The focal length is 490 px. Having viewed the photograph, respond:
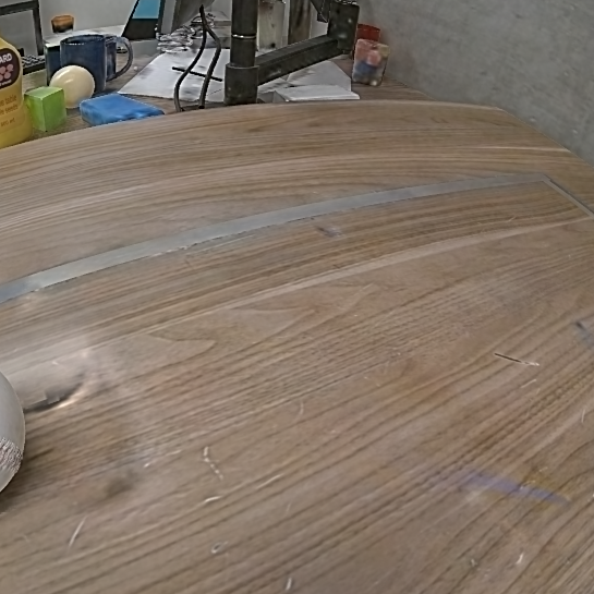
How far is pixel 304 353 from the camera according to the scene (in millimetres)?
291

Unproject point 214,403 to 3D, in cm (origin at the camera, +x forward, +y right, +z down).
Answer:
(25.2, -4.3, 5.6)

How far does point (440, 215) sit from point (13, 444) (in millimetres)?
411

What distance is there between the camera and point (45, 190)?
0.40 meters

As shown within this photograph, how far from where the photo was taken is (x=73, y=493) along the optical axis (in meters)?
0.20

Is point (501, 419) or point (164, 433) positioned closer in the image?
point (164, 433)

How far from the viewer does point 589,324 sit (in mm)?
383

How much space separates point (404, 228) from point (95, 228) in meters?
0.26

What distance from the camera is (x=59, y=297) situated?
294 millimetres

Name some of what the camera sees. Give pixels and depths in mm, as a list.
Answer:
- yellow mustard bottle (5, 125): 562 mm

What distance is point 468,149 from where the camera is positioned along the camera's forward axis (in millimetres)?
634

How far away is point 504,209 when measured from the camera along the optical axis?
0.51m

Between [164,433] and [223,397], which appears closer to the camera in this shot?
[164,433]

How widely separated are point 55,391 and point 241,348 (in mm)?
109

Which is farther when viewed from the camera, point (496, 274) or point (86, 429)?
point (496, 274)

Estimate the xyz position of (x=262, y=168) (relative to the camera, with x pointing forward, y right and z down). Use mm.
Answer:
(471, -30, -125)

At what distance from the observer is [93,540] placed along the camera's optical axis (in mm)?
182

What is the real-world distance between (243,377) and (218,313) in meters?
0.05
